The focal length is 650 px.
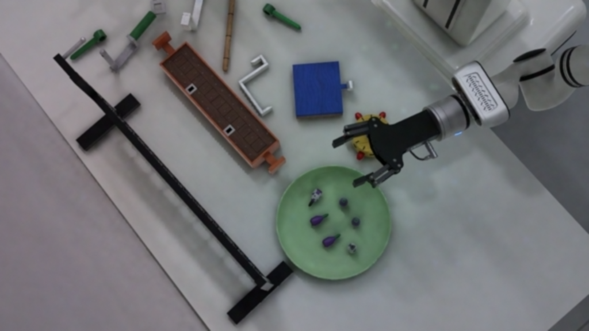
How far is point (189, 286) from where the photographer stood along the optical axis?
1.118m

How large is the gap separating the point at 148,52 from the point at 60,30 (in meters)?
0.178

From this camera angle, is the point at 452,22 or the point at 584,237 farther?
the point at 452,22

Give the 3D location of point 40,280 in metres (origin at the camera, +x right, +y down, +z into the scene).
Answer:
(-0.223, 0.101, 0.570)

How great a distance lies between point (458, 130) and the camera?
971mm

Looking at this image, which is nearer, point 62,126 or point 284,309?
point 284,309

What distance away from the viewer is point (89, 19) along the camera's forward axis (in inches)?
48.60

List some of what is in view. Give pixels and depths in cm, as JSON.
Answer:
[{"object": "stake", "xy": [98, 37], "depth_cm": 120.4}, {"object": "railing", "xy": [98, 129], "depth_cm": 117.2}, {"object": "trough", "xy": [228, 122], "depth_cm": 114.0}, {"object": "bracket", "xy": [241, 83], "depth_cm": 117.8}, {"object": "box", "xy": [320, 88], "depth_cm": 116.0}, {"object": "cane", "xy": [229, 31], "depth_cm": 120.5}]

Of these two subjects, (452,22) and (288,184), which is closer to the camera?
(288,184)

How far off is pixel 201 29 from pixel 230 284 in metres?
0.478

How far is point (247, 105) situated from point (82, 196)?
1.144 feet

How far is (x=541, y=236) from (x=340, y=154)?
37.1 centimetres

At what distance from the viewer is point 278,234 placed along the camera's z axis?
1.101 metres

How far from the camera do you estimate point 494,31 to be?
5.277 feet

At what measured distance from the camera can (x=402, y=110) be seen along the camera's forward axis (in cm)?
116.8

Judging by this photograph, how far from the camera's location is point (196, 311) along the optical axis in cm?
110.8

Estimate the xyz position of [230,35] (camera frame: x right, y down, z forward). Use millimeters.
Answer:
(-118, -241, 1206)

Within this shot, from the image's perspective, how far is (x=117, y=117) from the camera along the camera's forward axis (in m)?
1.041
